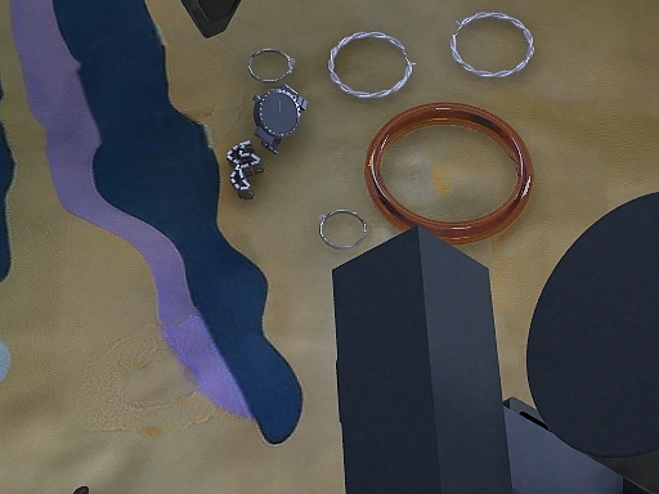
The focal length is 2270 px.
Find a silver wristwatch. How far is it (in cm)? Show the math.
Position in the image: (272, 106)
Edge pixels: (252, 98), (294, 130)
Apparent span = sqrt((294 - 252)^2 + (130 - 98)^2) = 53 px
True span ≈ 2.4 cm
Distance = focal length * true span / apparent span = 2270 * 2.4 / 53 = 102.8 cm
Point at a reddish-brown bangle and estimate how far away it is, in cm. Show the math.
Position in the image: (469, 229)
Edge pixels: (367, 150), (531, 193)
Apparent span = sqrt((531 - 367)^2 + (193 - 150)^2) = 170 px
True span ≈ 7.4 cm
Distance = focal length * true span / apparent span = 2270 * 7.4 / 170 = 98.8 cm
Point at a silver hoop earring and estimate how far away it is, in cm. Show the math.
Position in the image: (361, 93)
Edge pixels: (331, 50), (407, 78)
Apparent span = sqrt((407 - 331)^2 + (78 - 50)^2) = 81 px
True span ≈ 3.9 cm
Distance = focal length * true span / apparent span = 2270 * 3.9 / 81 = 109.3 cm
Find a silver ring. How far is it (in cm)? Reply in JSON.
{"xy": [281, 79], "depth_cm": 103.7}
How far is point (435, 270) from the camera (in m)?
0.491
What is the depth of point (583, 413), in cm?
44.7
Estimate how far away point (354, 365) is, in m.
0.489
